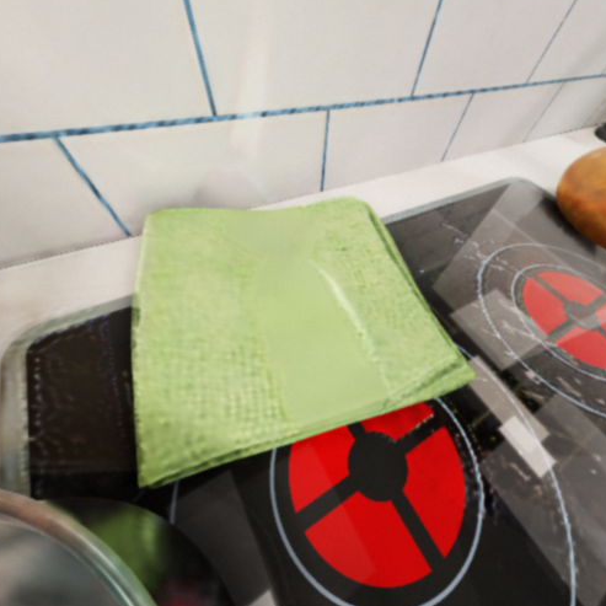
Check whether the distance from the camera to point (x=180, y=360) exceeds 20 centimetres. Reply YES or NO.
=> NO
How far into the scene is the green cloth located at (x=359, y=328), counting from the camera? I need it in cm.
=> It's roughly 7.4 centimetres from the lens.
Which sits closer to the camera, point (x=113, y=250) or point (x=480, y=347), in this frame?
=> Point (x=480, y=347) is the nearer one.
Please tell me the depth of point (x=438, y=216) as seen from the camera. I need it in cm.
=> Estimated at 12.7 centimetres.
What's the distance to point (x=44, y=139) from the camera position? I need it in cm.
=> 8.9 centimetres.
